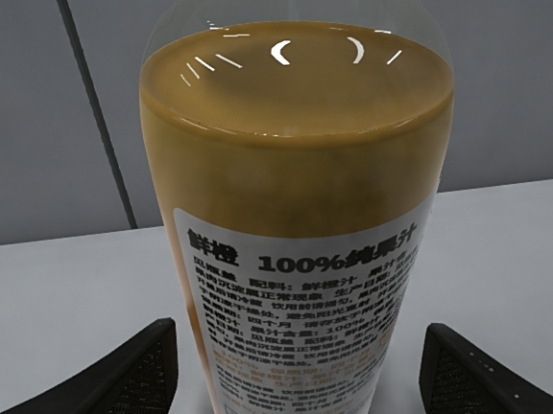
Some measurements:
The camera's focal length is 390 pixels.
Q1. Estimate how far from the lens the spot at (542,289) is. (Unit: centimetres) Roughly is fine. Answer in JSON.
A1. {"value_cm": 20}

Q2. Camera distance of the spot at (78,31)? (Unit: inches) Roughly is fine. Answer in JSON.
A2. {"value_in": 7}

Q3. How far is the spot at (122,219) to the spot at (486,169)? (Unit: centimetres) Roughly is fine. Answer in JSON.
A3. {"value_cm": 24}

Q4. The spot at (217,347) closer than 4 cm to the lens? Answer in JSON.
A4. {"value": false}

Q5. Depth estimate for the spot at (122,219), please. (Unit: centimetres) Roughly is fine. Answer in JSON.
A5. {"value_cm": 24}

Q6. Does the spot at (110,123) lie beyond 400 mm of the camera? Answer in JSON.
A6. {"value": false}

